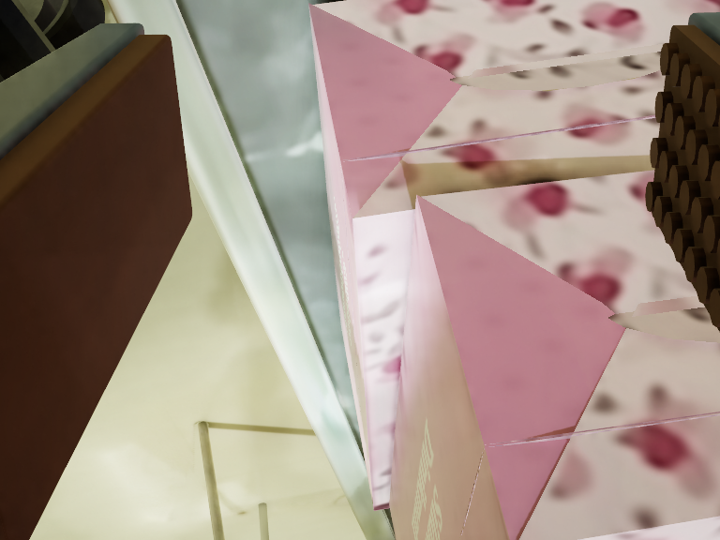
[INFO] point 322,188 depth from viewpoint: 28.3 centimeters
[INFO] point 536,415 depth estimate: 15.0 centimeters
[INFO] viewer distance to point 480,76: 21.1 centimeters
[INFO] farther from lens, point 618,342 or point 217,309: point 217,309
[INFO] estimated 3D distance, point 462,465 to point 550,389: 2.3 centimeters
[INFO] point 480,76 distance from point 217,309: 133.7 centimeters
